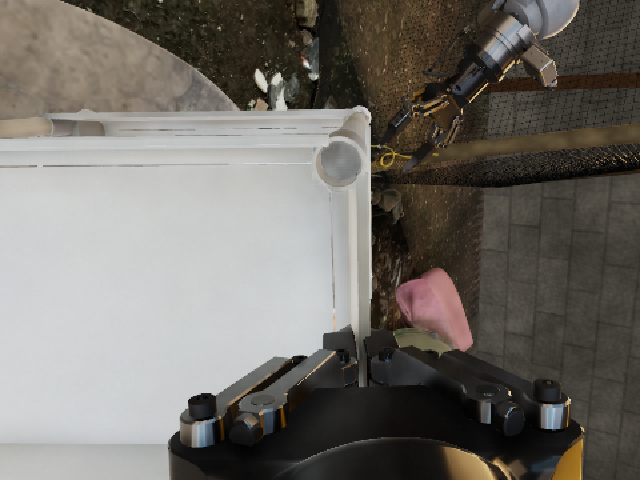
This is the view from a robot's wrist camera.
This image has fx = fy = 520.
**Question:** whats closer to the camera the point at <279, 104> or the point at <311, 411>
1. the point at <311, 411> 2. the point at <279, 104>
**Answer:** 1

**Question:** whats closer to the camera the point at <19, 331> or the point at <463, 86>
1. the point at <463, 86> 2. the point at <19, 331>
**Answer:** 2

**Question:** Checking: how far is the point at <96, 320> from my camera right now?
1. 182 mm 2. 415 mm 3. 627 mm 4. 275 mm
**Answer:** 4

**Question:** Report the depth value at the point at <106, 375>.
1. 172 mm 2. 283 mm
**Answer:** 2

